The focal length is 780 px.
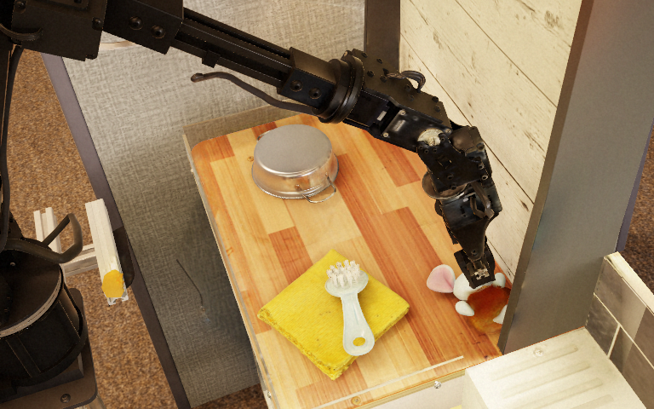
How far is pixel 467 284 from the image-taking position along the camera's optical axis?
715 mm

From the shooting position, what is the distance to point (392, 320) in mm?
704

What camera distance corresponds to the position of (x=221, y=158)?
34.98 inches

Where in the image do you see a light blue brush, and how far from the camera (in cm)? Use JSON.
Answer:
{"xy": [337, 283], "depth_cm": 72.3}

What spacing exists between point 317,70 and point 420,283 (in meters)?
0.293

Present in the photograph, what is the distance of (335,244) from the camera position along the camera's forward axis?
787 millimetres

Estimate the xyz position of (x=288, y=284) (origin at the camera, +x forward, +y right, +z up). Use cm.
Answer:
(75.6, -3.7, -7.7)

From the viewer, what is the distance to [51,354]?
66.2 cm

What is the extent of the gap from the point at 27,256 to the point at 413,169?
40.6 cm

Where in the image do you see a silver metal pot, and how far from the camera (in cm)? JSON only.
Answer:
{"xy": [309, 164], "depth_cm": 82.6}

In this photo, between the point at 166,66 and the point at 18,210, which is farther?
the point at 18,210

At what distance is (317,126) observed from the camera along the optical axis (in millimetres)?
917

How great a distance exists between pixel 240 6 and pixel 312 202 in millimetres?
232

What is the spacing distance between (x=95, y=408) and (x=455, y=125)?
65.4 centimetres

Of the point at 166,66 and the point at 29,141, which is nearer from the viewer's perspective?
the point at 166,66

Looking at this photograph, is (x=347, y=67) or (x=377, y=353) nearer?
(x=347, y=67)

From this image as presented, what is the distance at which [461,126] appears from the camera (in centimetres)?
61.2

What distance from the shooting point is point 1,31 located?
0.440m

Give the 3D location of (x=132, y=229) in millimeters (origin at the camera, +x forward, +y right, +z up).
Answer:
(996, -247, -32)
